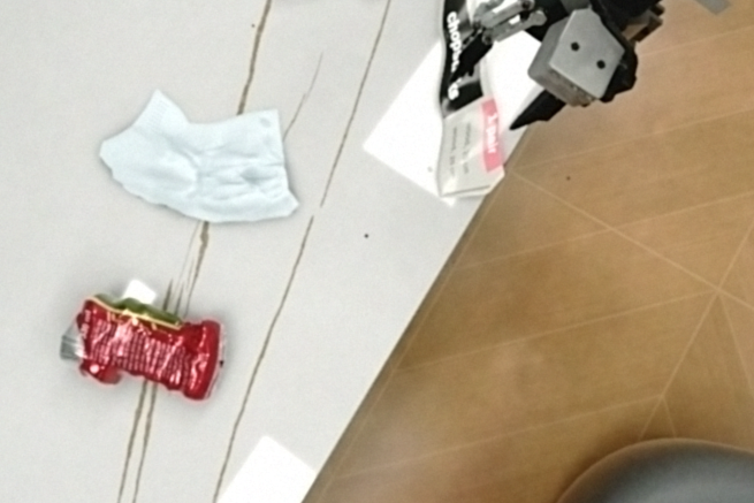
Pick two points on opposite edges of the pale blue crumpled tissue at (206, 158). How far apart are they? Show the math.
Actual span: about 16.1 cm
Edge pixels: (103, 142), (286, 172)
Span in the image = sqrt((286 - 103)^2 + (172 - 142)^2) = 185 px
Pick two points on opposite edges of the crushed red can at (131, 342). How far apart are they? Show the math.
Actual span: about 12.6 cm
Edge pixels: (65, 331), (225, 359)
Span in the image = sqrt((225 - 65)^2 + (359 - 331)^2) = 162 px
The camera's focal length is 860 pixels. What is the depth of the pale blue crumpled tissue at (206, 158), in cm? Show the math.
Depth = focal length * actual span / span in the image = 860 * 16.1 / 185 = 74.8 cm
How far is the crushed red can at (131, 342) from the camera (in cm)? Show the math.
Depth = focal length * actual span / span in the image = 860 * 12.6 / 162 = 66.9 cm
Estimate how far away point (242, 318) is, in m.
0.708
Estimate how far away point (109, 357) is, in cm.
65.4
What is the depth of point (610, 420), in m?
1.383
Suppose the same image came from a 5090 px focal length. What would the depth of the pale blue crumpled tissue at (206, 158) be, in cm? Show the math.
Depth = focal length * actual span / span in the image = 5090 * 16.1 / 185 = 443.0 cm
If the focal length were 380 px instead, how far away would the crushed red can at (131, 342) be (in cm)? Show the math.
Depth = focal length * actual span / span in the image = 380 * 12.6 / 162 = 29.6 cm
